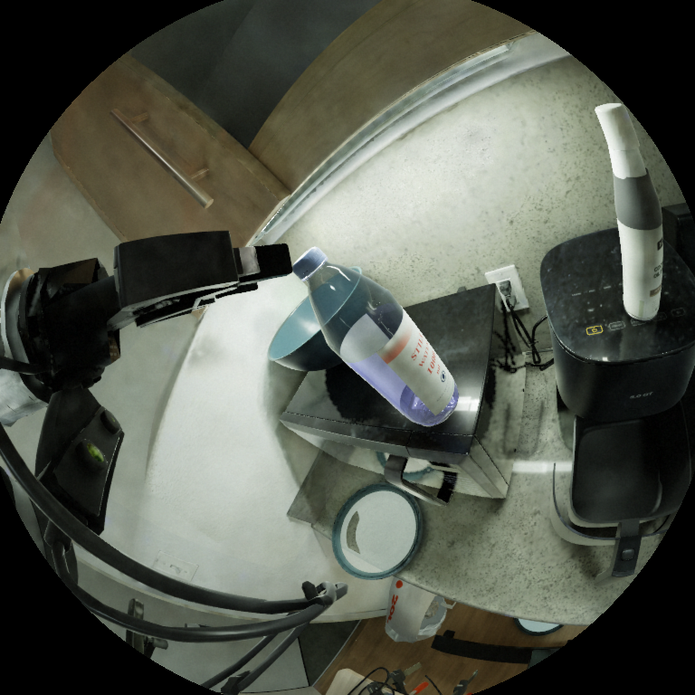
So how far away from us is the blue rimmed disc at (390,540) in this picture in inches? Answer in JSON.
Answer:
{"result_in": 18.2}
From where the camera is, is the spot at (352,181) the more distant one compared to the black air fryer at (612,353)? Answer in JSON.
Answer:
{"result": true}
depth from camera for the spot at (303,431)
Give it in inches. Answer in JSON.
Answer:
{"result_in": 20.8}
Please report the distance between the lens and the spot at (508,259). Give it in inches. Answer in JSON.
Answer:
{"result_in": 16.2}
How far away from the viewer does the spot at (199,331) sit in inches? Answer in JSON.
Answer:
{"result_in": 21.0}
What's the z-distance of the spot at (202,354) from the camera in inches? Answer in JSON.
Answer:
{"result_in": 20.9}
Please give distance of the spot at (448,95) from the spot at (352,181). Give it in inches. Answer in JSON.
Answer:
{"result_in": 10.1}
